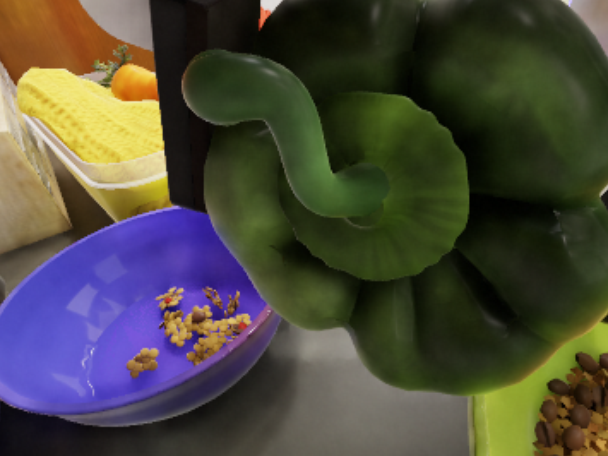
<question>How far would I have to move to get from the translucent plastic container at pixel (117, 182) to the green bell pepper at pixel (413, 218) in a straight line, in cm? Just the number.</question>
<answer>26.3</answer>
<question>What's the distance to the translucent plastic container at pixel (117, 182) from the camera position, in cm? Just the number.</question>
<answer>28.9</answer>
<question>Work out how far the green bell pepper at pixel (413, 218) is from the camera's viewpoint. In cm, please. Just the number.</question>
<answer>5.9</answer>
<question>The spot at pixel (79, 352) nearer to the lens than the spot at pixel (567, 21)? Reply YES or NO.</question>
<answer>NO</answer>
